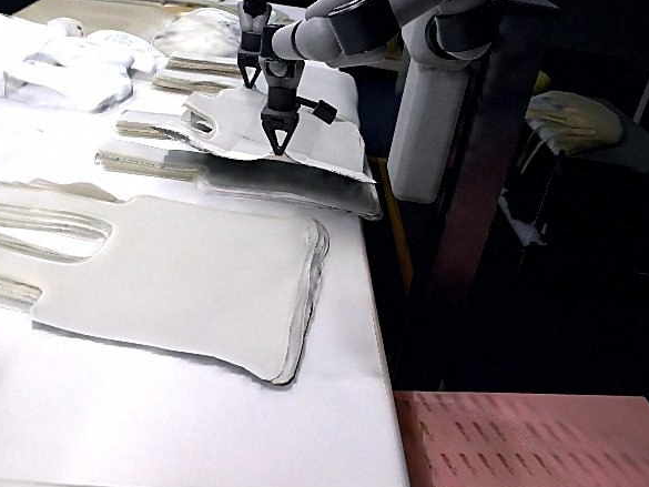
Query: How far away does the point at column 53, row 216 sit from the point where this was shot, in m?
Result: The point at column 53, row 216 is at a depth of 1.27 m.
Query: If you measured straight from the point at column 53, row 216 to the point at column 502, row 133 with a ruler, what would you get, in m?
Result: As the crow flies, the point at column 53, row 216 to the point at column 502, row 133 is 0.87 m.
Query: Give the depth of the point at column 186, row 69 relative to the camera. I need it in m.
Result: The range from the camera to the point at column 186, row 69 is 2.20 m.
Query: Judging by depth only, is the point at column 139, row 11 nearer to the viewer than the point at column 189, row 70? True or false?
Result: false
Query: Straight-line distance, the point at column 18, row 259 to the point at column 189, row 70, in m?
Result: The estimated distance from the point at column 189, row 70 to the point at column 18, row 259 is 1.21 m.
